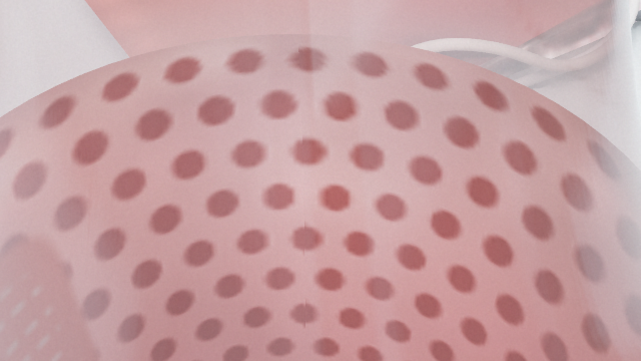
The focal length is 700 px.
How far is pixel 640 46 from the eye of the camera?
317 millimetres

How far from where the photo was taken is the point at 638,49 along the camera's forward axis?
31.6 cm

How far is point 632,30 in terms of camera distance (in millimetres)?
325

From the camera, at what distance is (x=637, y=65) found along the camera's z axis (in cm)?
30.8

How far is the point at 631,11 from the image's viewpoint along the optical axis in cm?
30.2

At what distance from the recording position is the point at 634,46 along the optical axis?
0.32 m
